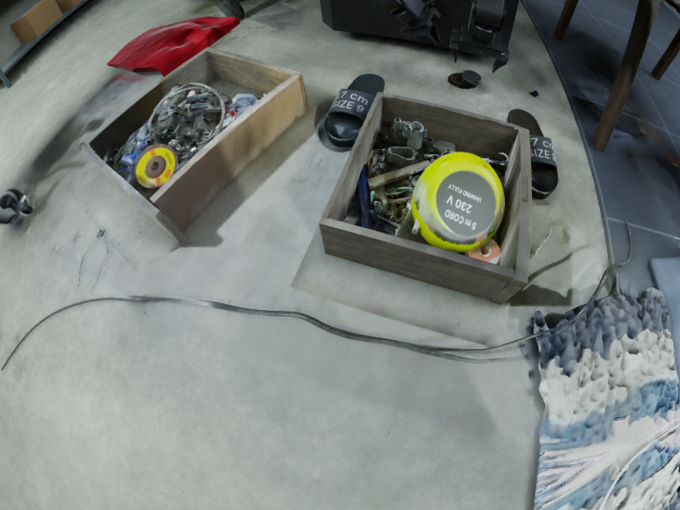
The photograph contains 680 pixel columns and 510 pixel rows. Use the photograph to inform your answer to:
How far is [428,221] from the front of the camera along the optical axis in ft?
1.755

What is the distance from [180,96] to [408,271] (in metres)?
0.679

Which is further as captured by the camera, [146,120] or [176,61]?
[176,61]

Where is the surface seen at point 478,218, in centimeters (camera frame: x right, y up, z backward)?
(23.4, 5.8, -53.4)

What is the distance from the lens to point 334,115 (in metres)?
0.745

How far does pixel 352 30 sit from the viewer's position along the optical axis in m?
0.878

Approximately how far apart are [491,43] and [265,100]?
1.776ft

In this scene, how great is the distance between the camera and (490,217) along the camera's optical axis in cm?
53.4

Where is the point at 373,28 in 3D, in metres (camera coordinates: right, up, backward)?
(0.115, 0.677, -0.848)

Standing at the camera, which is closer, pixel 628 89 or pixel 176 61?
pixel 628 89

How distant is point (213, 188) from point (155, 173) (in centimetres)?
14.1

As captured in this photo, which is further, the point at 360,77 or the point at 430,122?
the point at 360,77

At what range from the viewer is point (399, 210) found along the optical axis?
24.62 inches

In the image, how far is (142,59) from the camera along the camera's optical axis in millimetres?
931

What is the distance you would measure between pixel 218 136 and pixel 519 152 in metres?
0.592

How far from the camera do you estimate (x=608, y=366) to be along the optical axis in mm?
447

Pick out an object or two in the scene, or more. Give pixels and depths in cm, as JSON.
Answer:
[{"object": "wooden tool box", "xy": [366, 252], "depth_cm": 54.9}, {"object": "red cloth", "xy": [167, 48], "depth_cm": 93.7}, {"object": "round yellow cord reel", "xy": [462, 210], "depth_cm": 53.1}, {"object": "wooden furniture", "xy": [609, 111], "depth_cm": 60.1}, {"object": "orange yellow grinding disc", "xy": [165, 162], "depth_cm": 65.2}]

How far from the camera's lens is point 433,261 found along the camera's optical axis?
1.635 ft
